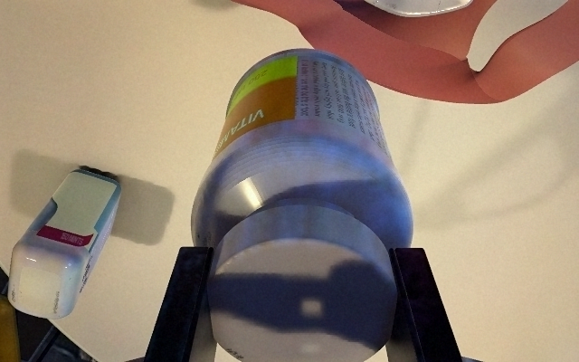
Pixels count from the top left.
Does the spot at pixel (11,2) appear deeper in the image than the spot at pixel (267,279)? (Y/N)
Answer: Y.
How much depth separates the spot at pixel (289,209) from the spot at pixel (70,232)?
Answer: Roughly 206 mm.
How far from the camera would you say the spot at pixel (458,301) is?
Answer: Roughly 429 mm.
How far back from the lens is the spot at pixel (254,123)?
Answer: Roughly 114 mm.
How far away from the viewer does the spot at pixel (311,335) sit?
Answer: Roughly 96 mm.
